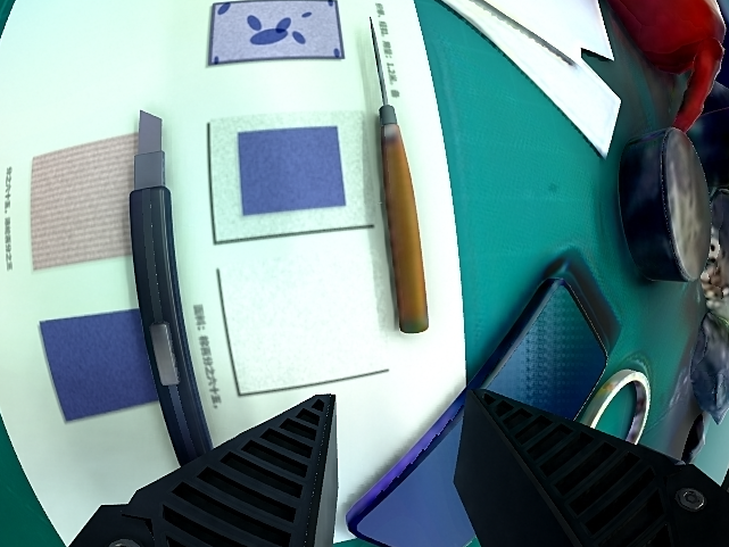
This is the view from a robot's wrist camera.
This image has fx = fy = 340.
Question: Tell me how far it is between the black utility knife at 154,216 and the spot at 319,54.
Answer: about 88 millimetres

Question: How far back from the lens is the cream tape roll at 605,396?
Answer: about 163 millimetres

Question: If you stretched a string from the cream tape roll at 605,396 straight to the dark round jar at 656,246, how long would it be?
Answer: about 96 millimetres

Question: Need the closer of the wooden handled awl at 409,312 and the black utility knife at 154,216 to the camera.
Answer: the black utility knife

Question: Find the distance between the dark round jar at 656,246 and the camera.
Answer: about 153 millimetres

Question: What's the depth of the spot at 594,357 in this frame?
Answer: about 155 millimetres

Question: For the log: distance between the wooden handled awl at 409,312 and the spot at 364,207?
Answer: about 41 millimetres

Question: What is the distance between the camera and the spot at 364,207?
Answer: about 124 millimetres

